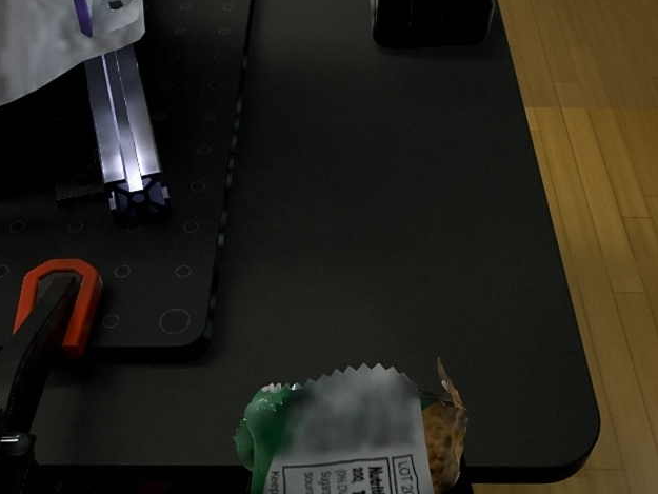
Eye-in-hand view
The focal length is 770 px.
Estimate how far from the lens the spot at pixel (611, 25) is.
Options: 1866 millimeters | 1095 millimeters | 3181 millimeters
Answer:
1866 millimeters
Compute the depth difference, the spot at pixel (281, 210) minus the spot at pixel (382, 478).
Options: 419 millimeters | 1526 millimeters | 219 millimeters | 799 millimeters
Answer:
219 millimeters
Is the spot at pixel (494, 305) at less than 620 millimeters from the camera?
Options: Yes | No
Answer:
Yes
